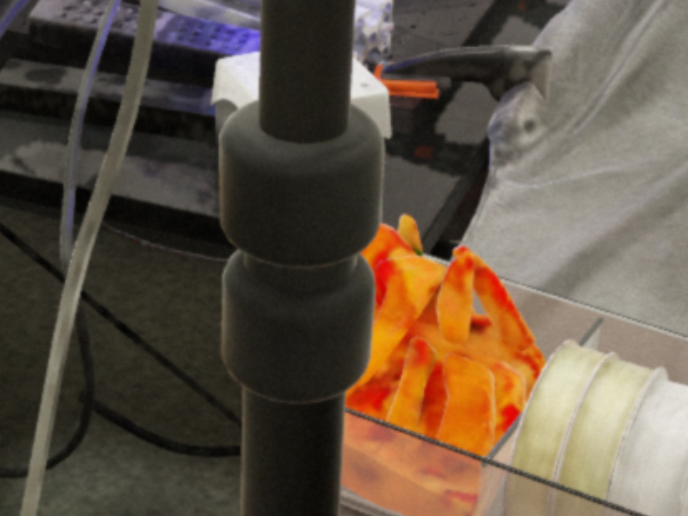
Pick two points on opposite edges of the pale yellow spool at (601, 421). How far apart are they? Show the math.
True size ≈ 2.2 cm
Endpoints: (576, 409), (625, 432)
Apparent size = √((625 − 576)² + (432 − 409)²) = 54 px
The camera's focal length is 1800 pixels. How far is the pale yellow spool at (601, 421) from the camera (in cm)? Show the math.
Depth = focal length × true size ÷ apparent size = 1800 × 2.2 ÷ 54 = 73.3 cm
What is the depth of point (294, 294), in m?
0.371
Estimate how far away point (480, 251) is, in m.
0.971
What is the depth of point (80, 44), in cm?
111.3
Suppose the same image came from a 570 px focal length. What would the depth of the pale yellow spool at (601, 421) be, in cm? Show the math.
Depth = focal length × true size ÷ apparent size = 570 × 2.2 ÷ 54 = 23.2 cm
